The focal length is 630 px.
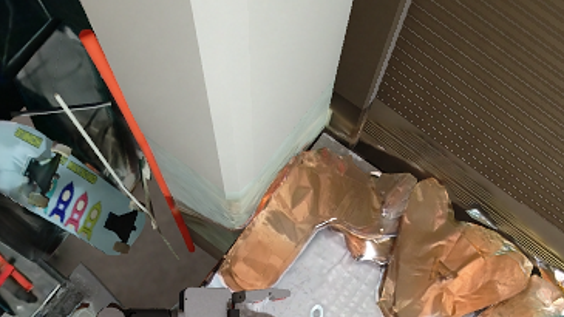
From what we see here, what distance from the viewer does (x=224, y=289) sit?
1497 millimetres

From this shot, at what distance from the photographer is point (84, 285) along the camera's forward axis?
2.263m

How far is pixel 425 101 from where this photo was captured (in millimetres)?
1449

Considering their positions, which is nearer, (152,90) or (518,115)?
(152,90)

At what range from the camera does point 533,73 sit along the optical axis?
1.128 m

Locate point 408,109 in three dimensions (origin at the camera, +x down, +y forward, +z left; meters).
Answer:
(-0.121, 1.529, -0.310)

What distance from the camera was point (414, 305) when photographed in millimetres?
1605

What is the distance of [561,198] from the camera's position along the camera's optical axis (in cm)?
136.7

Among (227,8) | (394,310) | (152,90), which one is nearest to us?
(227,8)

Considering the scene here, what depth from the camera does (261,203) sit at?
166.9 cm

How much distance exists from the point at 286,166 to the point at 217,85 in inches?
28.72

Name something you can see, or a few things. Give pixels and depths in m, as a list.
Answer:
- skateboard (51, 190): 1.970 m

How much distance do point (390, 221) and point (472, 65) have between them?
577 millimetres

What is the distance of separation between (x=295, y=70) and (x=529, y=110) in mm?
468

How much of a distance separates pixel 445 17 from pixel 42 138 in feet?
4.055

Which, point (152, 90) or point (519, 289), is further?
point (519, 289)

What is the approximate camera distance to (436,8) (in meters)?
1.185

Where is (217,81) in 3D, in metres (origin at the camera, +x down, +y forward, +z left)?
(-0.111, 0.941, 0.092)
